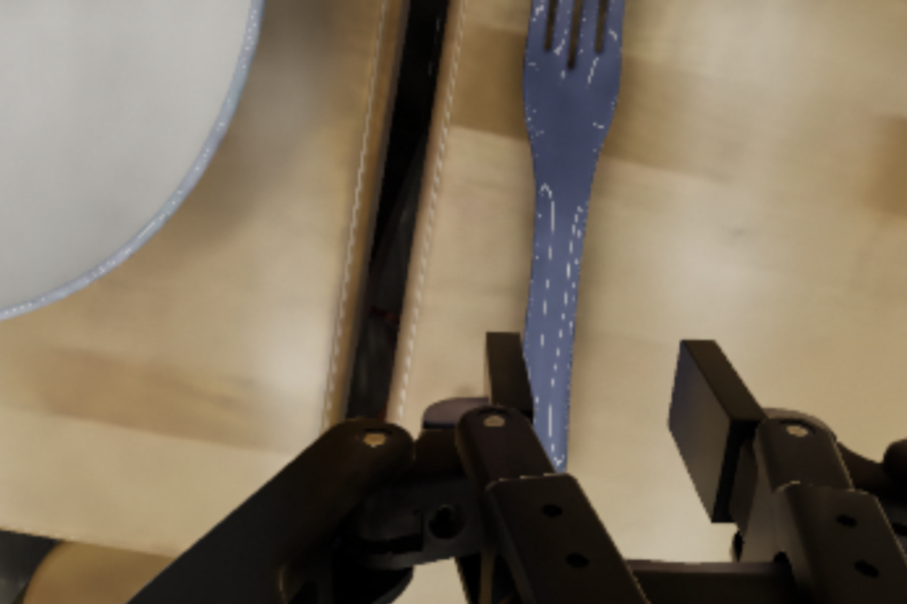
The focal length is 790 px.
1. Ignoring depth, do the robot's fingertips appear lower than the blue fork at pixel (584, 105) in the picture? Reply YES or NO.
YES
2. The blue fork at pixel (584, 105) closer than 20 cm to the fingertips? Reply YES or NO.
YES
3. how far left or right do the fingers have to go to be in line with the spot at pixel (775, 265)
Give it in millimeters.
right 65 mm
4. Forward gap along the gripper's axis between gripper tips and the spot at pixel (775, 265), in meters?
0.074 m
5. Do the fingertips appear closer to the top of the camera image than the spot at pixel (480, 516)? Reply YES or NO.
YES
